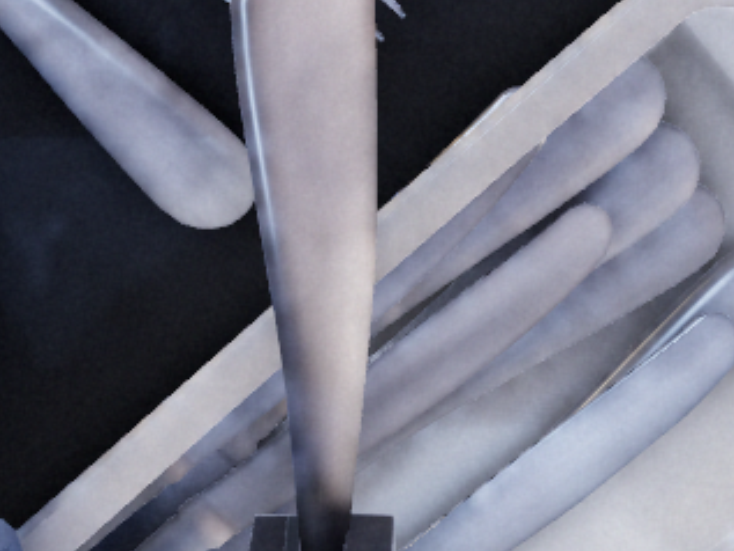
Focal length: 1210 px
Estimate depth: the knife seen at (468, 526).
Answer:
Its depth is about 272 millimeters.
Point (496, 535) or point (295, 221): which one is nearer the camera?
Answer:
Point (295, 221) is closest.
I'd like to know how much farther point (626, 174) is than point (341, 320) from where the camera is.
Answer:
That's about 83 millimeters.
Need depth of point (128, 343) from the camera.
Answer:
256 millimeters.
